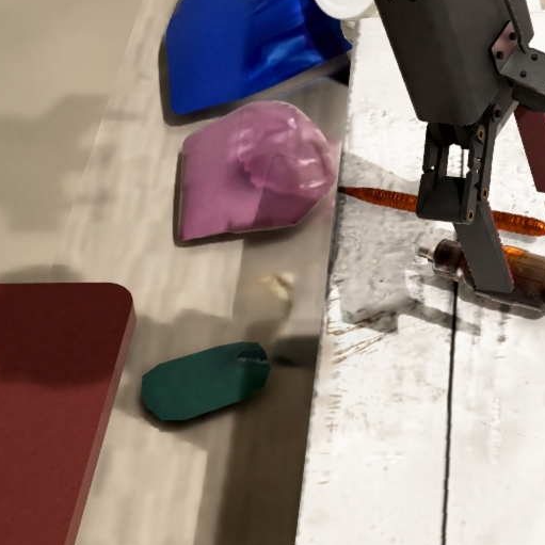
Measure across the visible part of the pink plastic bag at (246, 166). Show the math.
Actual size ≈ 13.8 cm
Opposite edges: (181, 175), (332, 156)
Size in pixels = √((332 − 181)² + (175 − 156)²) = 152 px
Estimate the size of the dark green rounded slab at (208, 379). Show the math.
Actual size ≈ 10.5 cm
Opposite edges: (144, 401), (267, 360)
Size in pixels = √((267 − 144)² + (401 − 360)²) = 130 px
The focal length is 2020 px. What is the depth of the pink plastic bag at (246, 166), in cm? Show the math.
Distance = focal length × actual size / size in pixels = 2020 × 13.8 / 152 = 183.4 cm
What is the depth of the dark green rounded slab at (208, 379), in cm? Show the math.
Distance = focal length × actual size / size in pixels = 2020 × 10.5 / 130 = 163.2 cm
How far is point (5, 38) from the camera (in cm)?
212.2
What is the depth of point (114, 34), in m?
2.108
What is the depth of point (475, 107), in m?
1.129
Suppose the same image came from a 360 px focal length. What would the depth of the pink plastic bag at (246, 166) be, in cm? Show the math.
Distance = focal length × actual size / size in pixels = 360 × 13.8 / 152 = 32.7 cm
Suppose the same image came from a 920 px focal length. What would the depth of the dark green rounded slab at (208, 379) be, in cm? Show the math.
Distance = focal length × actual size / size in pixels = 920 × 10.5 / 130 = 74.3 cm
